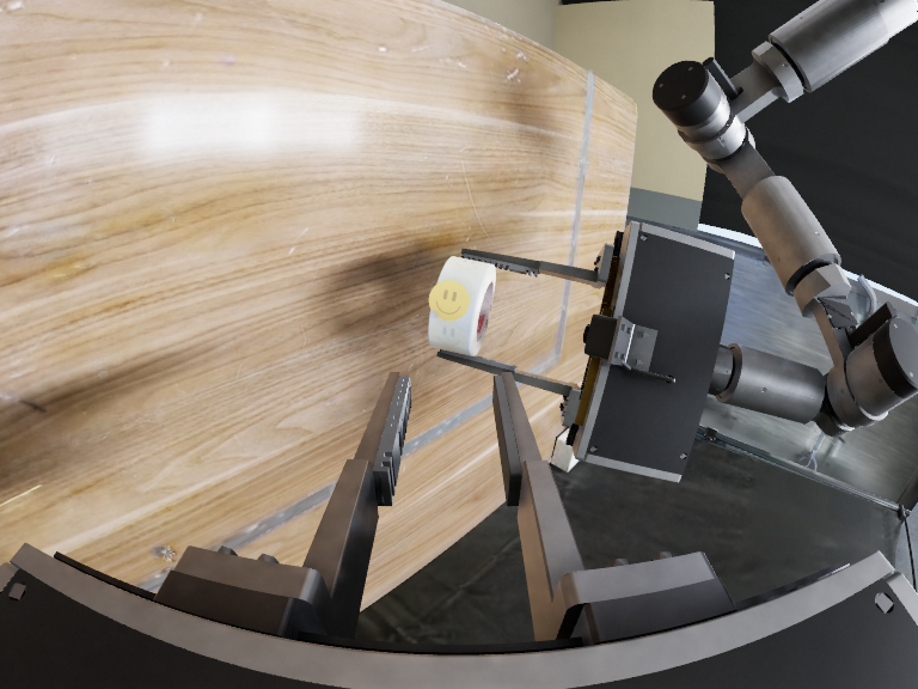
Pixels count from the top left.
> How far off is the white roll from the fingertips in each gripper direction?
right: 1.5 centimeters, up: 1.3 centimeters, forward: 12.5 centimeters
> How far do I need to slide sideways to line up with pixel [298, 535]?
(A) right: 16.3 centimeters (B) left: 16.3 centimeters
B
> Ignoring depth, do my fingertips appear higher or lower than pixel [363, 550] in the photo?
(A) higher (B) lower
A
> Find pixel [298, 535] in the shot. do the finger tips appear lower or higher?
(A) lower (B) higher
B
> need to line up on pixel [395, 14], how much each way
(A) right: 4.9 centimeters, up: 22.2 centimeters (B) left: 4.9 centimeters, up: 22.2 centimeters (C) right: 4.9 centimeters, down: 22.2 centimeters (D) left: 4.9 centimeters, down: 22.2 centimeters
B
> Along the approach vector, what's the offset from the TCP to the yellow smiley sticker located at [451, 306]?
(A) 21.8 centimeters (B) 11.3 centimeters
B
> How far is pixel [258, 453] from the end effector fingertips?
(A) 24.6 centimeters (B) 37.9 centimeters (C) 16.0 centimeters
A
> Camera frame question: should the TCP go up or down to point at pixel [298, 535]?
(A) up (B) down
B
